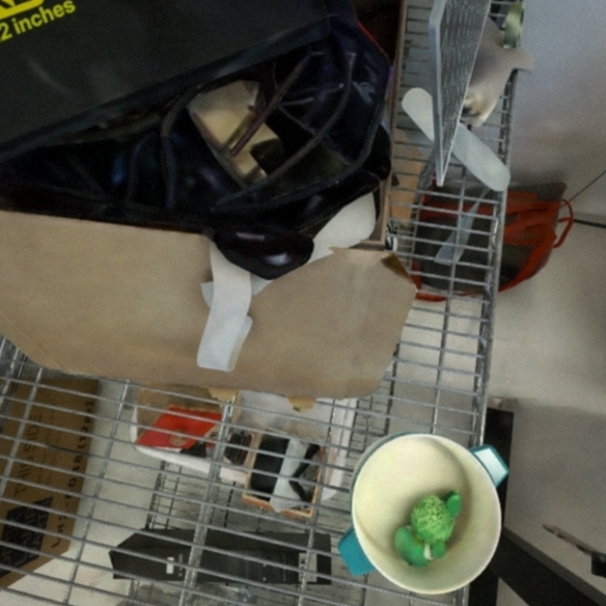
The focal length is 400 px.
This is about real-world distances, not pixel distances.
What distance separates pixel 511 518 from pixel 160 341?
1072 millimetres

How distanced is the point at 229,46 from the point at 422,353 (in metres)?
1.018

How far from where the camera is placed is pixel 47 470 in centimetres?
96.2

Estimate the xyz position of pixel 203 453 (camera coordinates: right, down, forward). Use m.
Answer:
(-0.183, 0.279, 0.723)

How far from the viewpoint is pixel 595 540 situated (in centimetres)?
99.1

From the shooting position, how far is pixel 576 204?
116.4 centimetres

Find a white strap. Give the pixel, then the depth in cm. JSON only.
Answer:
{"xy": [217, 293], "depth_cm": 22.0}

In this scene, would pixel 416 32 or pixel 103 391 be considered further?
pixel 103 391

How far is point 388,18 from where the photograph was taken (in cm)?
31.7

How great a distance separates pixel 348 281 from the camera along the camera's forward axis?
0.250 metres

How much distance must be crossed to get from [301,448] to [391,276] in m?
0.574

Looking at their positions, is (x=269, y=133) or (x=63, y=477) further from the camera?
(x=63, y=477)

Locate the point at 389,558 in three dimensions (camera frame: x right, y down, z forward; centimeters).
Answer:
(8.0, 23.8, 36.3)

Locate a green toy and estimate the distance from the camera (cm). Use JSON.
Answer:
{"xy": [432, 526], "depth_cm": 34.8}

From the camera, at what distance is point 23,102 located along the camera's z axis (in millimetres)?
231

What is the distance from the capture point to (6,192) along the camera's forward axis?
1.028 ft

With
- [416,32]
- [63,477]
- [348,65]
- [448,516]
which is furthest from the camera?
[63,477]

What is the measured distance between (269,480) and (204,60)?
679mm

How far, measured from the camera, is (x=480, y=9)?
40.9 centimetres
